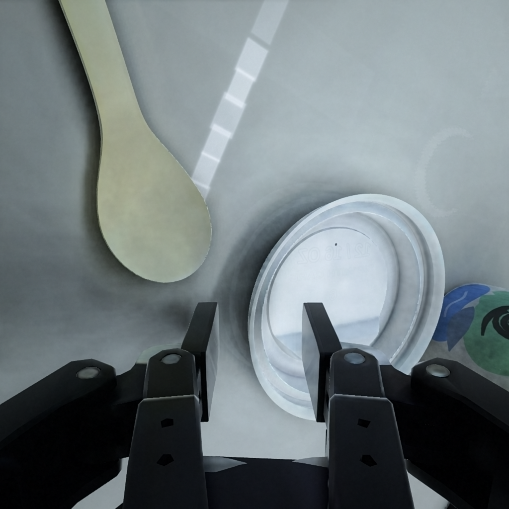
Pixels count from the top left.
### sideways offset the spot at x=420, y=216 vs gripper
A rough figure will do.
Right by 6 centimetres.

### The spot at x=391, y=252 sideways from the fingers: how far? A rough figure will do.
Right by 6 centimetres.

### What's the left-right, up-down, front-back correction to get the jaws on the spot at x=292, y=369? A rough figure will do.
Right by 1 centimetre, down by 3 centimetres and forward by 3 centimetres.

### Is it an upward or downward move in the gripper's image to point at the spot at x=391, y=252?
Up.

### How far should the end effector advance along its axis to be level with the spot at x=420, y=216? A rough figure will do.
3 centimetres.

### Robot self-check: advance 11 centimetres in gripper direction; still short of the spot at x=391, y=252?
Nope.

